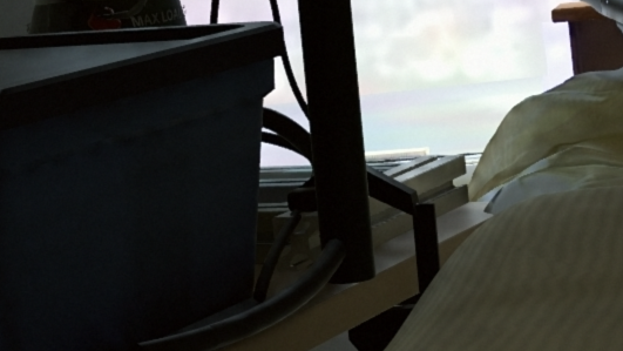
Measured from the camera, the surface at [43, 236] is 1.42 metres away.
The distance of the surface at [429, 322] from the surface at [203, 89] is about 0.21 metres.
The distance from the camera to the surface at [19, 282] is 1.40 metres.
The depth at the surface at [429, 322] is 1.48 metres.
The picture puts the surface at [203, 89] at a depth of 1.57 metres.
